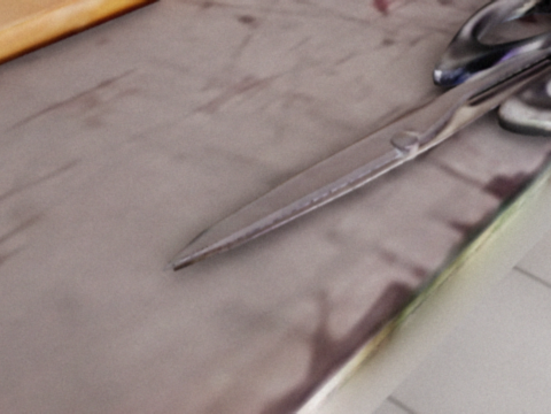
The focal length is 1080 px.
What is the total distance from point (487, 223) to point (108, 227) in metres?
0.111

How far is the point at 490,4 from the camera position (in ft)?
1.288

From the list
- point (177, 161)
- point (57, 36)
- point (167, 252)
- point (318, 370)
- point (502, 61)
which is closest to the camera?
point (318, 370)

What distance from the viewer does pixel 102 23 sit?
0.408 metres

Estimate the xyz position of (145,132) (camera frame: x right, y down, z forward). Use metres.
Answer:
(-0.042, -0.024, 0.354)

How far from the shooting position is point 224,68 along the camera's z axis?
1.256ft

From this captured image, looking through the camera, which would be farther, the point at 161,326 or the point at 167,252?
the point at 167,252

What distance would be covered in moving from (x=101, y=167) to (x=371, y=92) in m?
0.095

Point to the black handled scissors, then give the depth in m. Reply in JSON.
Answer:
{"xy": [338, 178], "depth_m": 0.323}

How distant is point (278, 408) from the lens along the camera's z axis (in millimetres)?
265

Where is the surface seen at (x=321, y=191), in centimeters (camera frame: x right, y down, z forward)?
(1.4, -0.5, 32.0)

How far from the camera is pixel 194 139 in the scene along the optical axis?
1.150 ft

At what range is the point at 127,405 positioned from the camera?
0.267 meters

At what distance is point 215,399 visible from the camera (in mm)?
268

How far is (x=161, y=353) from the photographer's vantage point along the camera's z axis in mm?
280

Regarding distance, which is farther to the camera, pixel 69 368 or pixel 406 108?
pixel 406 108

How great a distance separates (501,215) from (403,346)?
0.052 m

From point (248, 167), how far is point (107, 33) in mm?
98
